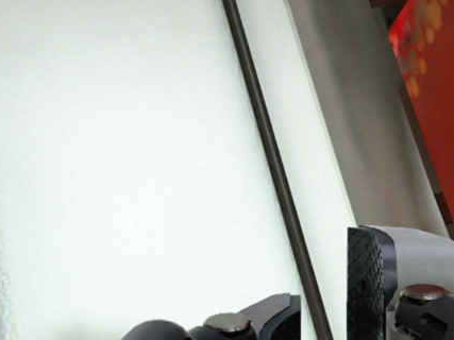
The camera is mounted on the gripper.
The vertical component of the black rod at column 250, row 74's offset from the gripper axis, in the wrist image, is 6.6 cm up.
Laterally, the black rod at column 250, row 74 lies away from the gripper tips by 2.8 cm to the left.
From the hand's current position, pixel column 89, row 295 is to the left.
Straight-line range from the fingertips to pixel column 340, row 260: 7.3 cm.
